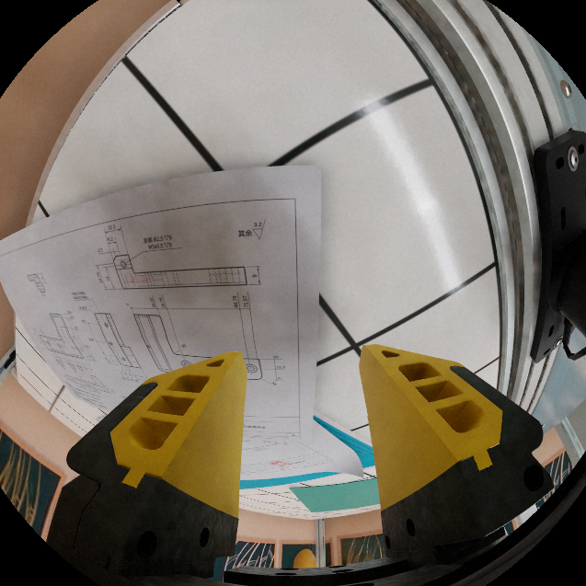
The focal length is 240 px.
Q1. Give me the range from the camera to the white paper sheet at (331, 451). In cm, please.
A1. Depth: 21cm.

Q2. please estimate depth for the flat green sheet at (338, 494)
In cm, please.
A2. It's about 33cm away.

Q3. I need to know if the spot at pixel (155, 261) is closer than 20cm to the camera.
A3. Yes

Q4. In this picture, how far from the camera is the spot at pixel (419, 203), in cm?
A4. 9cm from the camera.

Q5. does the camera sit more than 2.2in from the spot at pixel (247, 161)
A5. Yes

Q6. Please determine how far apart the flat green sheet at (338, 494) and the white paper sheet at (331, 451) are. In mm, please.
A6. Around 251mm.

